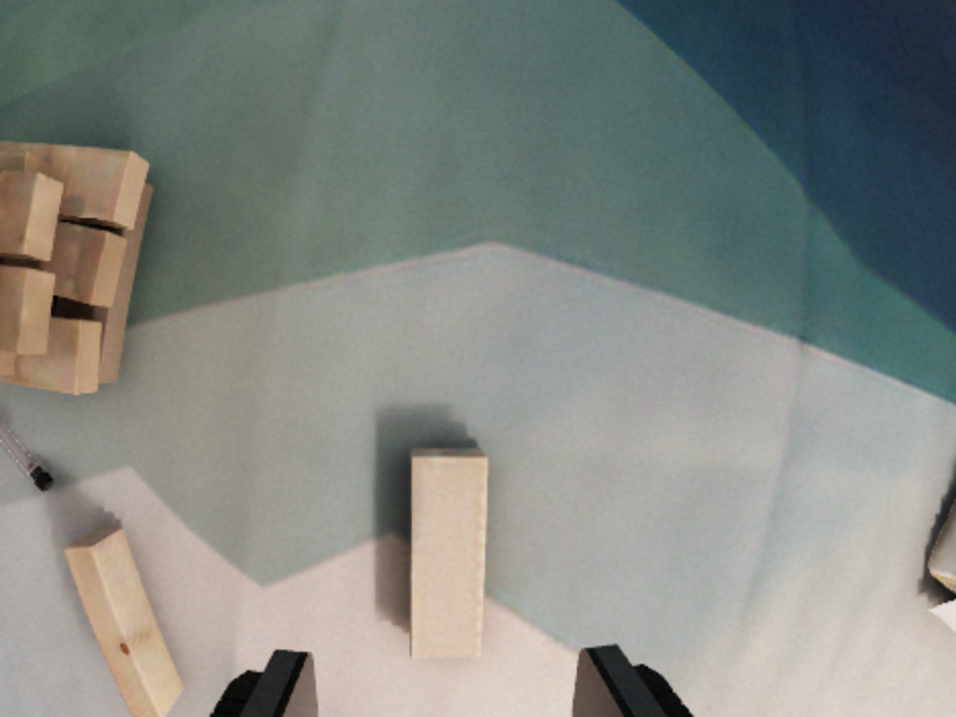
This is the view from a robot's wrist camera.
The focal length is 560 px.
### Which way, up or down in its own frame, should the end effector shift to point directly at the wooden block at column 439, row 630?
Down

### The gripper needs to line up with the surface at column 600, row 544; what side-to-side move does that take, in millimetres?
61 millimetres to the right

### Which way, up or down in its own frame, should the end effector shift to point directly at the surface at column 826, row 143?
Up

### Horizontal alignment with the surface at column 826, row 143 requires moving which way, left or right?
Right

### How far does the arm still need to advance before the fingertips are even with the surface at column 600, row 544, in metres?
0.099 metres

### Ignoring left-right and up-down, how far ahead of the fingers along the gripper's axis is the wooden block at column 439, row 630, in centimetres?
8.2 centimetres

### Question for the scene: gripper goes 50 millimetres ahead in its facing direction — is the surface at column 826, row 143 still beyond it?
Yes

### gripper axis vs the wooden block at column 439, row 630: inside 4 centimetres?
Yes

